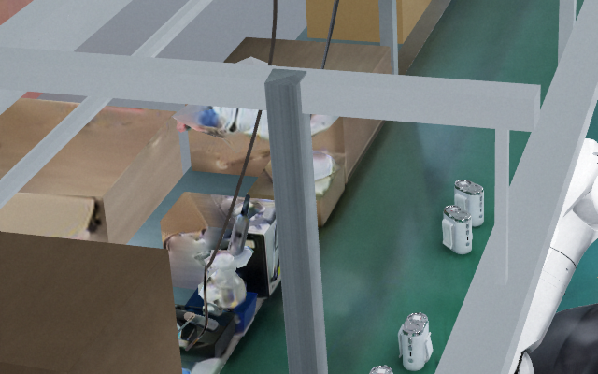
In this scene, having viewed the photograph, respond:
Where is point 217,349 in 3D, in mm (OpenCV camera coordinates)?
(-146, 290, 2602)

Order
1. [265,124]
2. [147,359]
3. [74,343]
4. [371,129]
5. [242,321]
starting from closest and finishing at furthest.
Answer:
1. [74,343]
2. [147,359]
3. [242,321]
4. [265,124]
5. [371,129]

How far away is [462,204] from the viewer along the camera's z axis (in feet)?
9.81

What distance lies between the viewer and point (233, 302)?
2.65m

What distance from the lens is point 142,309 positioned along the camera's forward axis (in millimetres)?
2121

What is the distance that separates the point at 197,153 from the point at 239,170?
10.3 cm

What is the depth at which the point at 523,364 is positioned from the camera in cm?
198.2

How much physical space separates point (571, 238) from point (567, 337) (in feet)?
1.67

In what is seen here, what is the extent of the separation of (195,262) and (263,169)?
48.7 centimetres

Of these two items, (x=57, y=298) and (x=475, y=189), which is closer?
(x=57, y=298)

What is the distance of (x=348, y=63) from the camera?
338.0cm

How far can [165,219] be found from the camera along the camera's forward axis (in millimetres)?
2798

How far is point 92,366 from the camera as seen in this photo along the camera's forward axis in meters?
1.98

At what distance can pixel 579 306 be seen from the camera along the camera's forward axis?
261.7 centimetres

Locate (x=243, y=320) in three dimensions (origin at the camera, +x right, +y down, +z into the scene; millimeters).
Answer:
(-102, 244, 2661)

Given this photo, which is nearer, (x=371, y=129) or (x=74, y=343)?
(x=74, y=343)

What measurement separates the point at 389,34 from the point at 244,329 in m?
1.18

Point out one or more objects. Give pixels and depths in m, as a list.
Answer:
- thin curved cable (235, 195): 2.257 m
